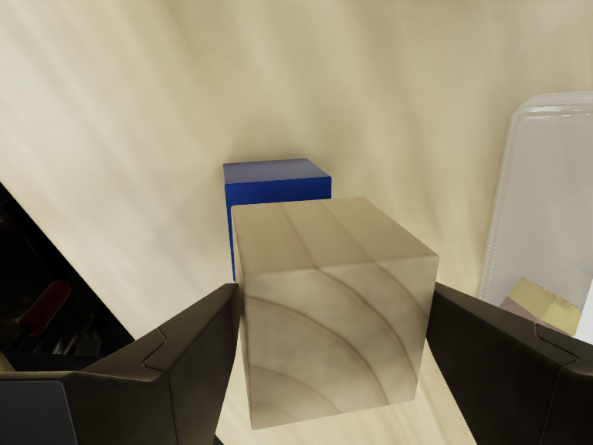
[request] What's the z-distance of the point at (218, 380) from the camera? Use a full sentence.
[reply] From where the picture was taken, the point at (218, 380) is about 85 mm away.
[request] How far is the point at (545, 419) from me, looking through this camera? Use a full sentence.
[reply] From the viewpoint of this photo, the point at (545, 419) is 63 mm away.
[request] What's the depth to the point at (441, 104)? Use a full sentence.
[reply] Along the camera's viewing axis, the point at (441, 104) is 228 mm out.
[request] Please report the distance between the lens and the point at (16, 331). Use a full sentence.
[reply] The camera's distance to the point at (16, 331) comes out to 882 mm.
[request] Depth of the point at (147, 236) from the viewer? Use a full sentence.
[reply] In camera coordinates, the point at (147, 236) has a depth of 218 mm.
[request] What's the spatial distance between the point at (147, 236) and the point at (16, 331)? Use a full sentence.
[reply] The real-world distance between the point at (147, 236) and the point at (16, 331) is approximately 935 mm.
[request] distance camera the point at (384, 140)
Use a full sentence.
[reply] The camera is separated from the point at (384, 140) by 228 mm.
[request] Estimate the distance between the camera and the point at (481, 383). Use a full sentence.
[reply] The z-distance from the camera to the point at (481, 383) is 80 mm.
